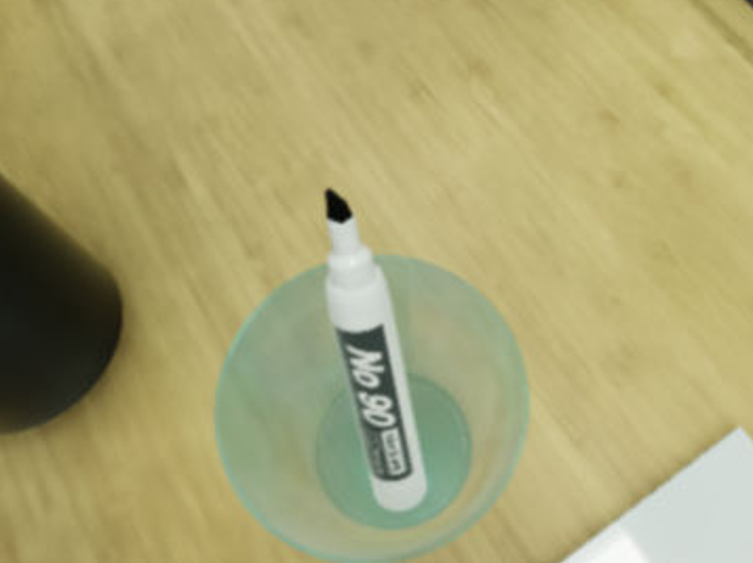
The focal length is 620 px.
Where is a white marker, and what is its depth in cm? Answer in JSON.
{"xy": [380, 363], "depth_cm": 16.8}
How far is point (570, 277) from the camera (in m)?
0.254
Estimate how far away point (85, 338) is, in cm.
22.5
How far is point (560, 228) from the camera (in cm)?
26.2
